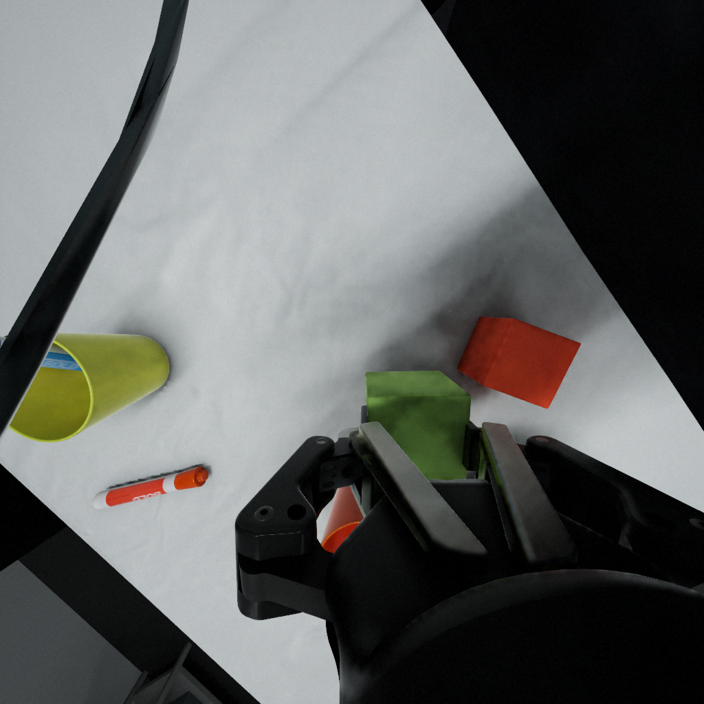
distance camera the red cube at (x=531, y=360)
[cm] 18.4 cm.
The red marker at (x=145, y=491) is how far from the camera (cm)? 25.4 cm.
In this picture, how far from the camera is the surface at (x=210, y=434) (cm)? 26.2 cm.
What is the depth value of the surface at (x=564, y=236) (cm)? 21.9 cm.
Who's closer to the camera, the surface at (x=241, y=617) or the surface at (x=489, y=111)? The surface at (x=489, y=111).
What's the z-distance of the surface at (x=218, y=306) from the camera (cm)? 23.9 cm.
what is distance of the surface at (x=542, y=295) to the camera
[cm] 22.8 cm.
